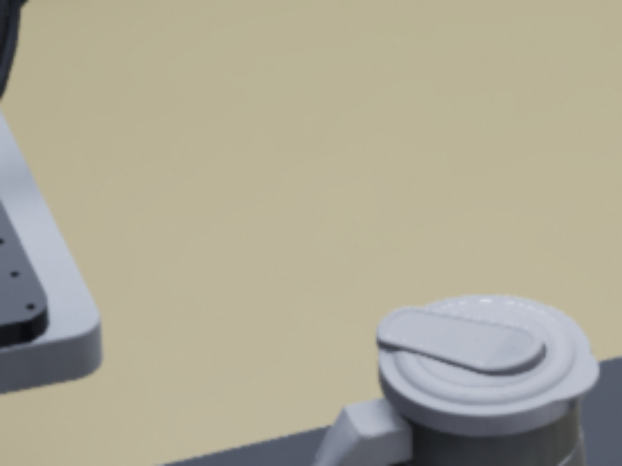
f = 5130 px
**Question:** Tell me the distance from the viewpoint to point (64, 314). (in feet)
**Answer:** 8.2 ft.

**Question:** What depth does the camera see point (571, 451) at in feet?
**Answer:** 6.9 ft.

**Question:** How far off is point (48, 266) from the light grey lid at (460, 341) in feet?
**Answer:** 1.6 ft.

